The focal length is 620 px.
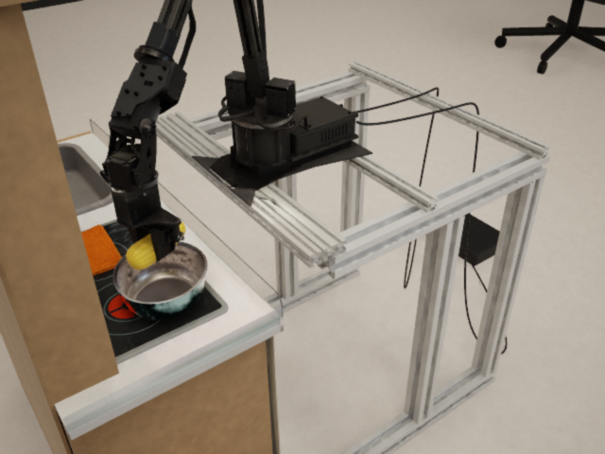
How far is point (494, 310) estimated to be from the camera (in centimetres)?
122.7

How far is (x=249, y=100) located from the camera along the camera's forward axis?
926 mm

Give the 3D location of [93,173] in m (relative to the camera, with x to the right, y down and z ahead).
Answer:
(-0.365, -0.093, 1.084)

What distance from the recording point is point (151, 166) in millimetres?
673

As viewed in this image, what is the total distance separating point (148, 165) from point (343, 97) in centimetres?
73.4

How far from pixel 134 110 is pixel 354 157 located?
1.420 feet

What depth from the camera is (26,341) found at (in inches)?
24.09

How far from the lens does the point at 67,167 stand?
46.13 inches

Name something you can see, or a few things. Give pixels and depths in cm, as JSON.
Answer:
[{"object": "yellow corn", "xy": [139, 261], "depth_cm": 72.7}]

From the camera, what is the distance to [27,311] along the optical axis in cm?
59.7

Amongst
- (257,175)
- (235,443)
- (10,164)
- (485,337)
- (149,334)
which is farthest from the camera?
(485,337)

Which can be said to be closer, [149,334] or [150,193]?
[150,193]

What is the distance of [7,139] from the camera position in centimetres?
51.0

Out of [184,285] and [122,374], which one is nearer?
[122,374]

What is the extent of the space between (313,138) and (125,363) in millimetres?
441

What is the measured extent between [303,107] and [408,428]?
65.8cm

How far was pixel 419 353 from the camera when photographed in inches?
45.35

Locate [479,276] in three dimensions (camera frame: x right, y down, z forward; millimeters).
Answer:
(469, 131, 1647)
